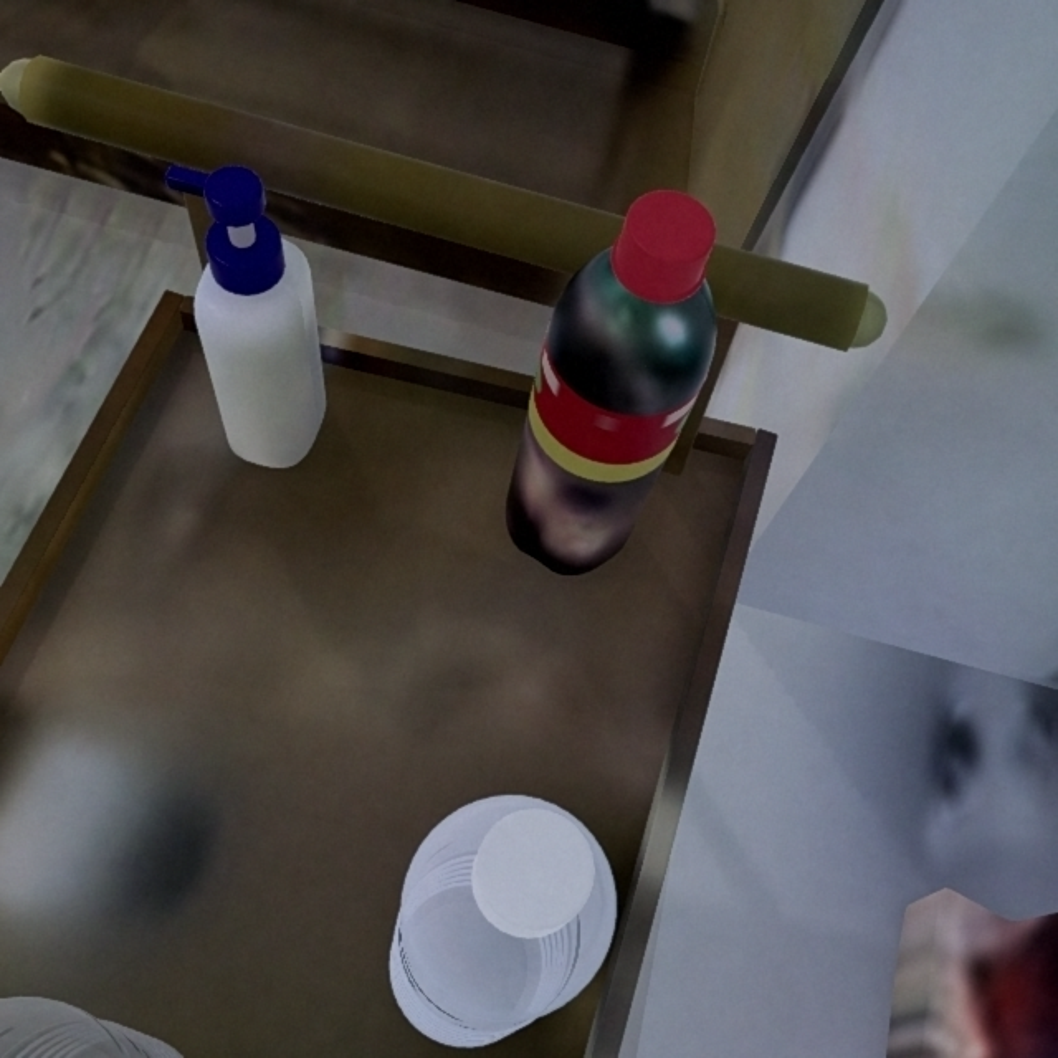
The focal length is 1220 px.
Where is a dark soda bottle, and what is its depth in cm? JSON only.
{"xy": [632, 371], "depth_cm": 42.5}
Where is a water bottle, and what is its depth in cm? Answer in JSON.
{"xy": [471, 906], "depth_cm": 31.8}
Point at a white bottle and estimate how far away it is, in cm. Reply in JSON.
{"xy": [257, 349], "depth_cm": 50.1}
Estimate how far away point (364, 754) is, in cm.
53.8
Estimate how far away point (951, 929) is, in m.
0.73
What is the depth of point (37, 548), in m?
0.54
